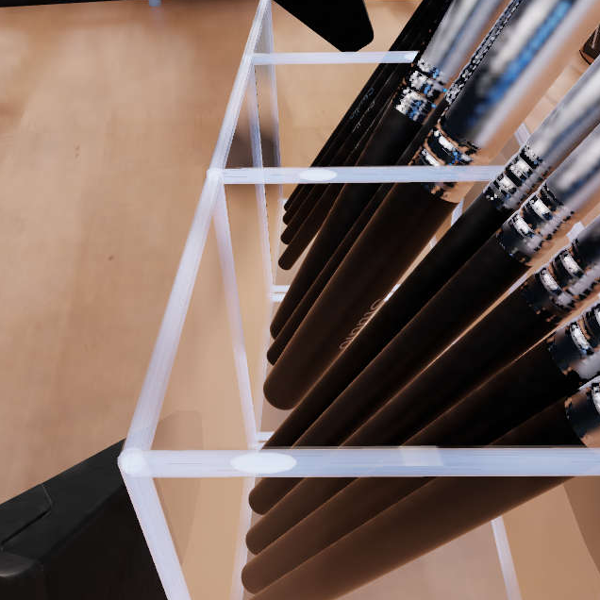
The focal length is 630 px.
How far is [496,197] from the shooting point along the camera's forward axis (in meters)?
0.100

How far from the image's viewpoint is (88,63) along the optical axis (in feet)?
1.294

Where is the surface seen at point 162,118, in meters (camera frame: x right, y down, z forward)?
(-0.073, -0.096, 0.333)

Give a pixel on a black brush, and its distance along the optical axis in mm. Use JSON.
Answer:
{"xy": [429, 337], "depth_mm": 101}

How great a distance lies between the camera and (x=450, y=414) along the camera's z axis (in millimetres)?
85

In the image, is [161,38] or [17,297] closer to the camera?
[17,297]

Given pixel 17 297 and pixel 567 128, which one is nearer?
pixel 567 128

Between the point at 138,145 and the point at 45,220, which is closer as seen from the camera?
the point at 45,220

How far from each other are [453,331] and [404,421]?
16 mm

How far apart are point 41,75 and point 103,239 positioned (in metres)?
0.190

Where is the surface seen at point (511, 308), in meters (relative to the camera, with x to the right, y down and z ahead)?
(0.028, 0.001, 0.083)

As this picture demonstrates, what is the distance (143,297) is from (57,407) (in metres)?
0.051

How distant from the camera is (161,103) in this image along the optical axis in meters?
0.347

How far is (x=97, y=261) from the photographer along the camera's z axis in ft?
0.790

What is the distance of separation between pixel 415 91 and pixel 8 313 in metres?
0.158

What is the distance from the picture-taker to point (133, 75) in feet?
1.239

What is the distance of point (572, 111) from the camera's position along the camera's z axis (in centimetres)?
9.1

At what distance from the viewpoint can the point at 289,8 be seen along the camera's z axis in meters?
0.189
